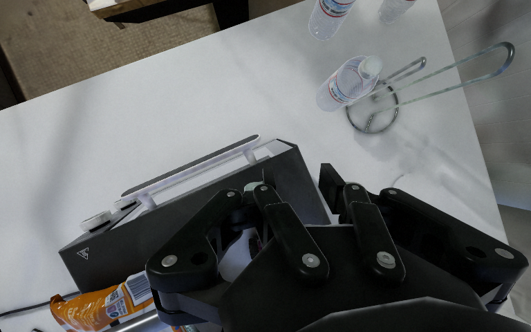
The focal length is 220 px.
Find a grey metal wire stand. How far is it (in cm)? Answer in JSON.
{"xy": [512, 54], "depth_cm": 23.1}
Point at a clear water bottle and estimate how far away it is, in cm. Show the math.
Location: (341, 89)
Edges: (336, 71), (354, 100)
Apparent size = sqrt((354 - 336)**2 + (100 - 71)**2) = 34 px
Real size ~ 6.0 cm
Distance = focal length * real size / apparent size = 220 * 6.0 / 34 = 38.8 cm
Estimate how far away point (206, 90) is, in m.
0.488
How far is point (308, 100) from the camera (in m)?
0.502
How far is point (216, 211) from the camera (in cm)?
10.3
